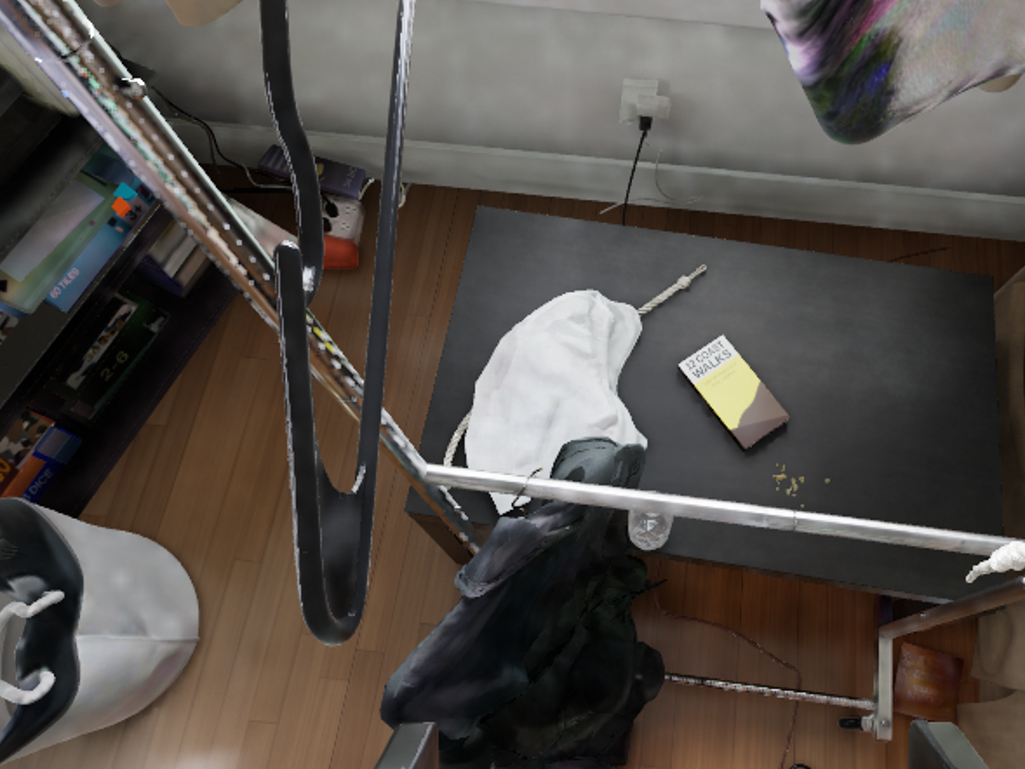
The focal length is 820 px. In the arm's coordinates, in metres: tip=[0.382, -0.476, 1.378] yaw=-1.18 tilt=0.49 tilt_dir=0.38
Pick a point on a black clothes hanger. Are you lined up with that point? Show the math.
Black clothes hanger: at (298, 272)
Going straight down, the gripper lands at: (628, 715)
Error right in the image ≈ -0.091 m
Error up in the image ≈ 0.105 m
Image right, in the arm's axes = (cos(yaw), sin(yaw)) = (cos(-1.18), sin(-1.18)) = (0.381, -0.925)
Image up, in the arm's axes = (-sin(yaw), cos(yaw)) = (0.925, 0.381)
Move = error right × image right + error up × image up = -0.091 × (0.381, -0.925) + 0.105 × (0.925, 0.381) = (0.062, 0.124) m
Target = tip + move = (0.382, -0.476) + (0.062, 0.124) = (0.444, -0.352) m
Distance to move = √(0.062² + 0.124²) = 0.139 m
Lined up (within 0.02 m)? 0.139 ≥ 0.02, so no
